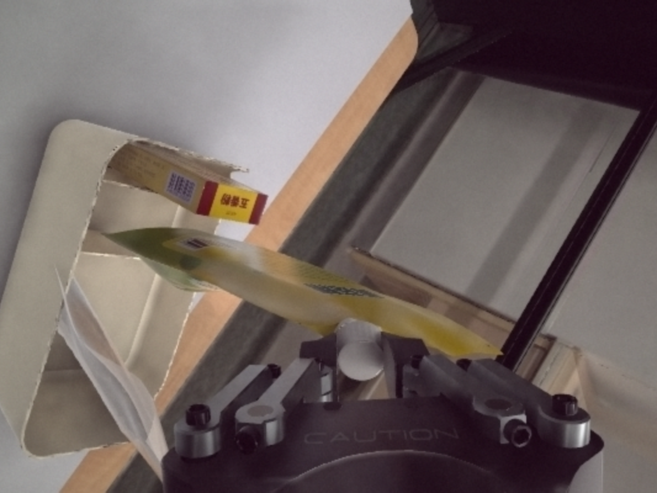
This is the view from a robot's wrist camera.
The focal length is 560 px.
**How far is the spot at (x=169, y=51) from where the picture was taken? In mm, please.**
approx. 440 mm

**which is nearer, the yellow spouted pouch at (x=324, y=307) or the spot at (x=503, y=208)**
the yellow spouted pouch at (x=324, y=307)

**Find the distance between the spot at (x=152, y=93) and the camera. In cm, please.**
approx. 44.2 cm

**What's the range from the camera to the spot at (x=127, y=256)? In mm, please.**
approx. 410 mm

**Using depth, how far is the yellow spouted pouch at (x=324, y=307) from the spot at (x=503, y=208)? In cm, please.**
approx. 143.0 cm

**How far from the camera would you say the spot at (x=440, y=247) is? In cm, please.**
approx. 161.5 cm

